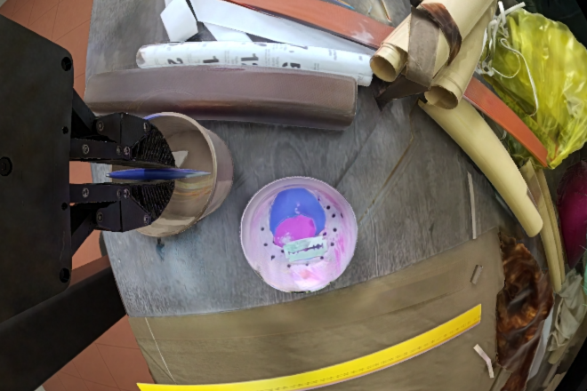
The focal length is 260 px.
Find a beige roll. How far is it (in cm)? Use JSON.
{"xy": [470, 10], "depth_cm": 15.5}
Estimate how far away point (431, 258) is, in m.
0.251
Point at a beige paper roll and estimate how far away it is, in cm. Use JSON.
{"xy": [464, 131], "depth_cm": 21.2}
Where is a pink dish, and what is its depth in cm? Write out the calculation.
Pixel: (261, 250)
Opposite edges: (298, 175), (298, 293)
Size in pixels = 293 - 175 = 118 px
Real size ≈ 10.9 cm
Distance = focal length · real size / size in pixels = 260 · 10.9 / 118 = 24.0 cm
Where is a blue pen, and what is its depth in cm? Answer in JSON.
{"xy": [140, 174], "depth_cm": 18.1}
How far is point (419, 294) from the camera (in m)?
0.254
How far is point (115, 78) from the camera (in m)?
0.223
